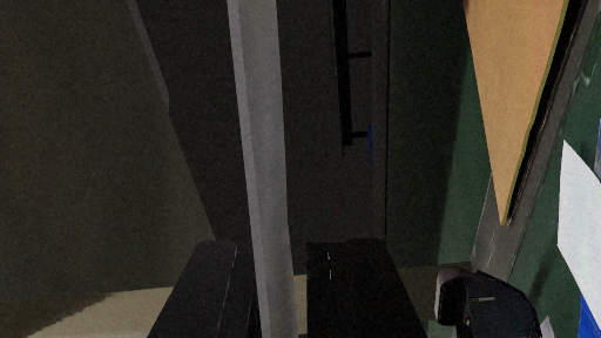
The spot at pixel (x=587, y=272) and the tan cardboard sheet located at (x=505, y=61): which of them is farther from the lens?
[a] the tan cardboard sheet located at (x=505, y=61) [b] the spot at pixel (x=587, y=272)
a
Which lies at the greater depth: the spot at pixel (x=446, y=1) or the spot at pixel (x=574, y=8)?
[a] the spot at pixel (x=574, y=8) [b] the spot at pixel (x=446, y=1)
b
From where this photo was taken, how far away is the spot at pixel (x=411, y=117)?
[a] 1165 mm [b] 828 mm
a
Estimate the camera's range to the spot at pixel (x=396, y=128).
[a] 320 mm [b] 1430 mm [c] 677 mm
b
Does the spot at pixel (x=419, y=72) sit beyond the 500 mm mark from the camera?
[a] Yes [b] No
a
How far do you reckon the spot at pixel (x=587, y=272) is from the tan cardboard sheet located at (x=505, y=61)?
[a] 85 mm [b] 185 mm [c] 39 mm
b
